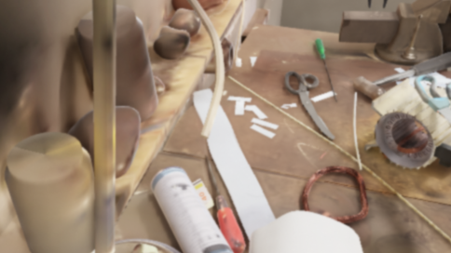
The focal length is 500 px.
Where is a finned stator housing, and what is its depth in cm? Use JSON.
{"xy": [393, 142], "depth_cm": 91.9}
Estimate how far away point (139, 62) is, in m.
0.604
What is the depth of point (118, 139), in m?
0.583
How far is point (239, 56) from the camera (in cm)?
126.4
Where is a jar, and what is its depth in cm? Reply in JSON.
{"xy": [40, 202], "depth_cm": 43.4}
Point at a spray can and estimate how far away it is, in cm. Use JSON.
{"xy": [184, 205], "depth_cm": 77.8}
